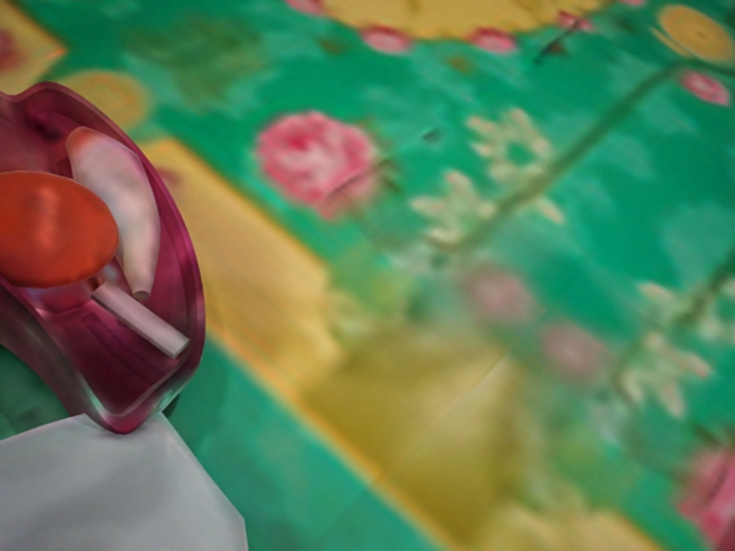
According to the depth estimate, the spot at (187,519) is 349mm from the camera.
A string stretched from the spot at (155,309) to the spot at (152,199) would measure 56mm.
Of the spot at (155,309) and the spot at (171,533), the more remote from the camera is the spot at (155,309).
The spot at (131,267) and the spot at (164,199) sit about 57mm from each other.
